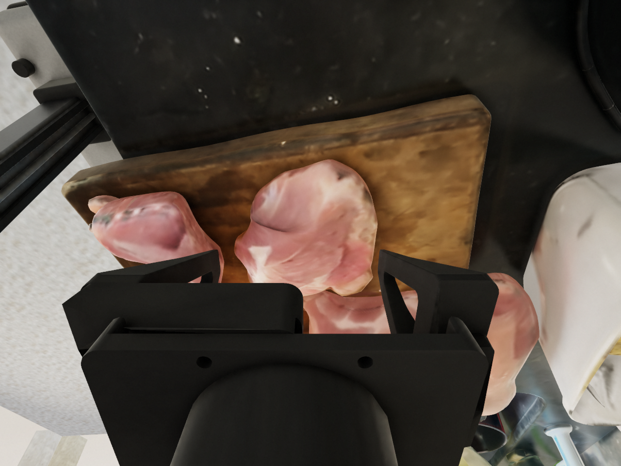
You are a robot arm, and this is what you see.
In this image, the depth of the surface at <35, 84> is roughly 91.3cm.
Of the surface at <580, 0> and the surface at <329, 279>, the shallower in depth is the surface at <580, 0>.
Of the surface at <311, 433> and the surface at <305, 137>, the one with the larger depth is the surface at <305, 137>.
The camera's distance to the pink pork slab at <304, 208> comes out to 20.9cm.
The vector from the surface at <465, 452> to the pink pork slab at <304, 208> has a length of 80.5cm.
